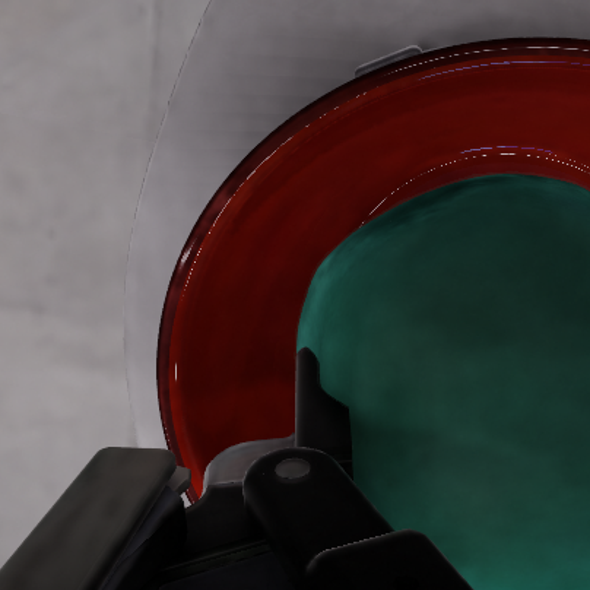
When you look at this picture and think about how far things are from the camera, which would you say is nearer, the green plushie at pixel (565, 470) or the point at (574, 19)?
The green plushie at pixel (565, 470).
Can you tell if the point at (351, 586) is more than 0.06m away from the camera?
Yes.
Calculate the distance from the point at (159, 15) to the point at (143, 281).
0.447m.
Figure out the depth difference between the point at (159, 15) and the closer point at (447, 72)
0.515m.
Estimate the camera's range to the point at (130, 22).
0.715m.
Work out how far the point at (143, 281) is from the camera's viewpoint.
0.309m.
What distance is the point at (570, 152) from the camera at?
0.247m.
